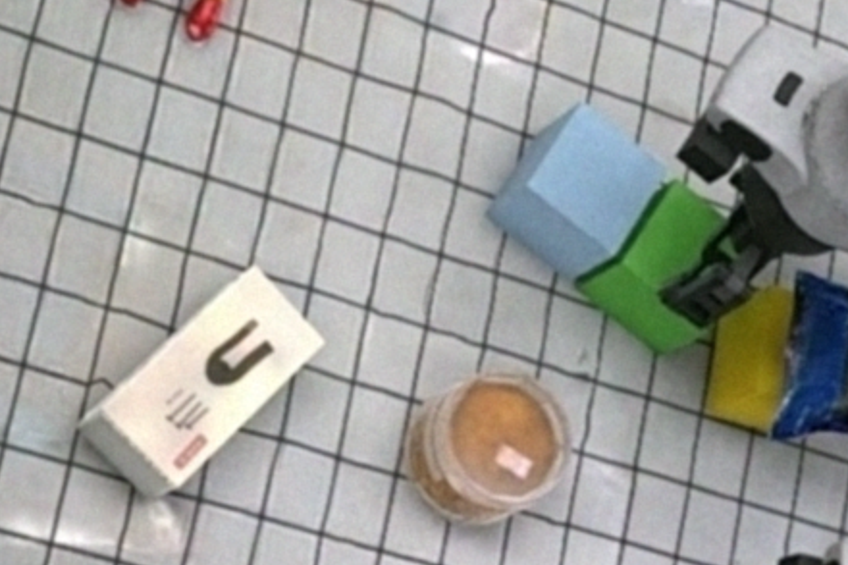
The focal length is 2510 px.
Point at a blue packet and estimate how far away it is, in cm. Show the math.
Pixel: (816, 349)
Endpoints: (811, 433), (836, 283)
Apparent size = sqrt((836 - 811)**2 + (433 - 283)**2) = 152 px
Actual size ~ 9.5 cm
Distance from the camera = focal length * actual size / apparent size = 2510 * 9.5 / 152 = 156.9 cm
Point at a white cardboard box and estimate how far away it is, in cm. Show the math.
Pixel: (226, 369)
Endpoints: (115, 466), (290, 303)
Apparent size = sqrt((290 - 115)**2 + (466 - 303)**2) = 239 px
Actual size ~ 13.6 cm
Distance from the camera = focal length * actual size / apparent size = 2510 * 13.6 / 239 = 142.8 cm
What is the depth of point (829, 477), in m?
1.650
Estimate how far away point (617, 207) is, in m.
1.535
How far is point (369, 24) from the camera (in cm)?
155.8
